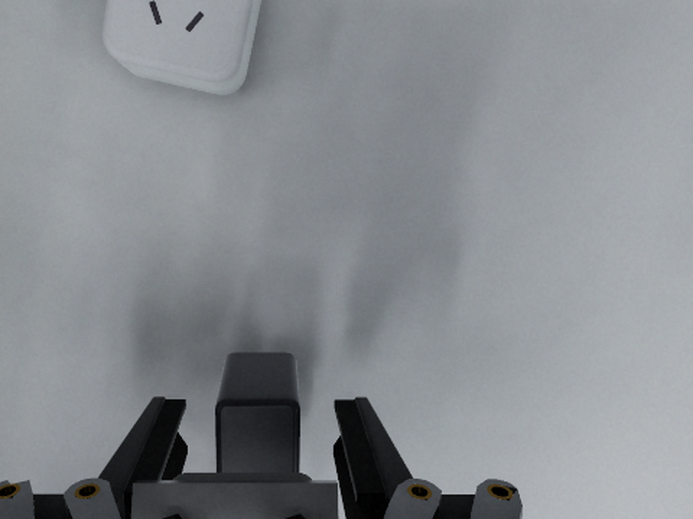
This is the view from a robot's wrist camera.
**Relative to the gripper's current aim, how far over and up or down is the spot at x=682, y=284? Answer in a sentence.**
The end effector points straight at the spot at x=682, y=284 after shifting 18.8 cm to the right and 4.1 cm up.

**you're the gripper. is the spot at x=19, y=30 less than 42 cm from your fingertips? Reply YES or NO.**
YES

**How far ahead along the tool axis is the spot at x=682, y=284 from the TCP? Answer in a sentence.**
Measured along the approach axis, the fingertips are short of the spot at x=682, y=284 by 4.7 cm.

